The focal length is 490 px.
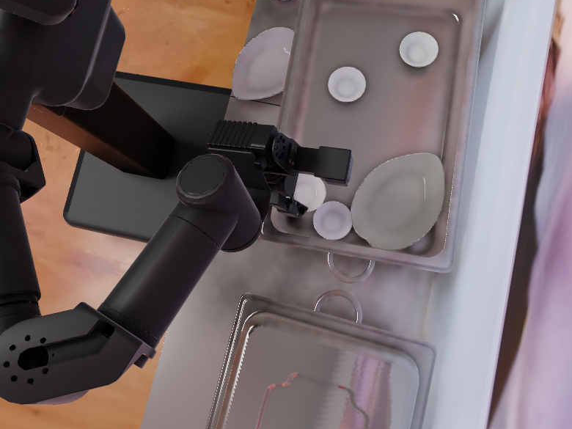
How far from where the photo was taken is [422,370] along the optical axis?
80.9 cm

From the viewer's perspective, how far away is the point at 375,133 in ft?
3.094

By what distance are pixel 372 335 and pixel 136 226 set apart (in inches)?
40.26

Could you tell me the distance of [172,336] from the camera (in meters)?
1.054

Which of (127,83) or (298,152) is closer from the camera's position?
(298,152)

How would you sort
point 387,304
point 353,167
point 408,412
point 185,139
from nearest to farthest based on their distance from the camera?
point 408,412, point 353,167, point 387,304, point 185,139

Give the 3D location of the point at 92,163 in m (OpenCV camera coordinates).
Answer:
(-0.663, -0.176, 1.654)

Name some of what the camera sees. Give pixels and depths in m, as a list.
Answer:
- steel chafing dish (408, 341): 0.823 m
- small white bowl (418, 42): 0.954 m
- oval dish (416, 189): 0.918 m

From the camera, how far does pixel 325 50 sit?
38.38 inches

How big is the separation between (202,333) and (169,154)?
74.5 centimetres

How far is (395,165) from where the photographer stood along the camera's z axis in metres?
0.909

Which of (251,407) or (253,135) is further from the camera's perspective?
(251,407)

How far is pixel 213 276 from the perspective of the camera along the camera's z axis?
1065mm

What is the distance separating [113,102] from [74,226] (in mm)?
654

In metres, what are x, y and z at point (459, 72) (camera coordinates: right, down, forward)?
(0.318, -0.260, 0.914)

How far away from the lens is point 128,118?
126.7cm

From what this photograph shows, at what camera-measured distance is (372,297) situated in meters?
1.032

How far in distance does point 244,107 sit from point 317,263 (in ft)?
1.270
